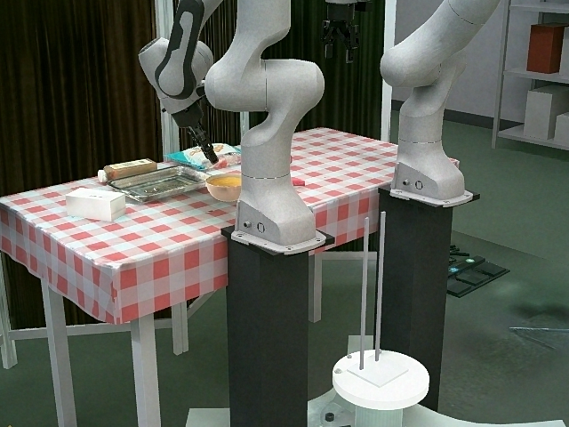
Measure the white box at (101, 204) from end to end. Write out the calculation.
Actual span ≈ 14.5 cm
Opposite edges: (65, 200), (126, 208)
Span in the image = √((126 − 65)² + (208 − 200)²) = 62 px
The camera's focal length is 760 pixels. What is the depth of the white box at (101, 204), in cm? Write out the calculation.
Depth = focal length × actual span ÷ span in the image = 760 × 14.5 ÷ 62 = 177.7 cm
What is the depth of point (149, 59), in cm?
186.8
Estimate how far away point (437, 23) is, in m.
1.793
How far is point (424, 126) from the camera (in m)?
1.928
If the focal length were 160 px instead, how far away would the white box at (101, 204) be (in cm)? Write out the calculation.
Depth = focal length × actual span ÷ span in the image = 160 × 14.5 ÷ 62 = 37.4 cm
